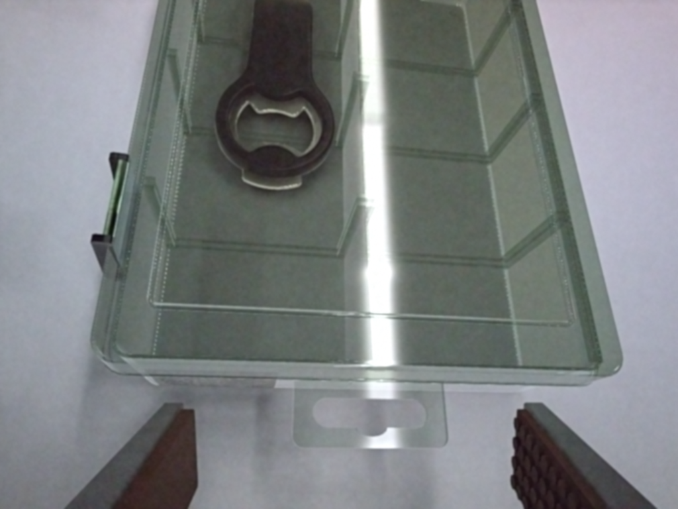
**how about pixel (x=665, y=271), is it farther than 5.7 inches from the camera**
yes

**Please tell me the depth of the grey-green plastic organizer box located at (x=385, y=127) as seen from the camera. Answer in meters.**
0.152 meters

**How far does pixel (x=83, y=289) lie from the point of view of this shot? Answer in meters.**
0.164 meters

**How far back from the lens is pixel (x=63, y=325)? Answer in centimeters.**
15.8 centimeters

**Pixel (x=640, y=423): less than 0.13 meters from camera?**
no

